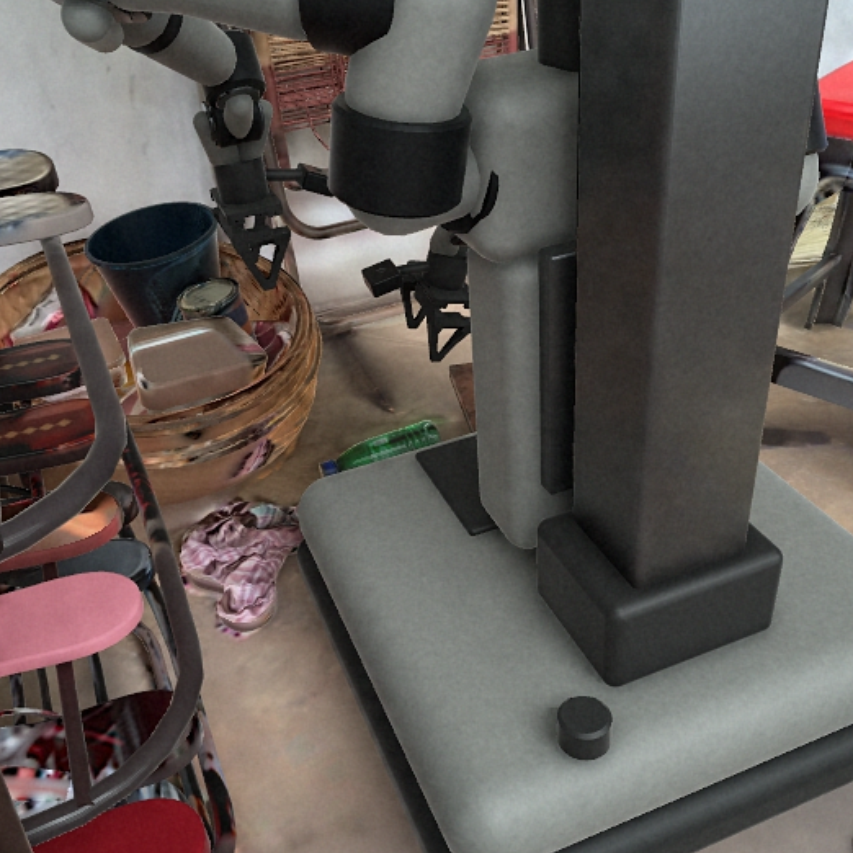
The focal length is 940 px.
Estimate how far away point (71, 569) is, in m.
0.900
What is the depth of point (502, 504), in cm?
84.1
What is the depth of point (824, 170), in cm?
109.6
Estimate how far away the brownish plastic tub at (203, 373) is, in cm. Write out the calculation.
Real size ≈ 17.5 cm
Edge pixels: (132, 373), (256, 342)
Size in pixels = √((256 − 132)² + (373 − 342)²) = 128 px
Distance from the camera = focal length × real size / size in pixels = 940 × 17.5 / 128 = 128.5 cm
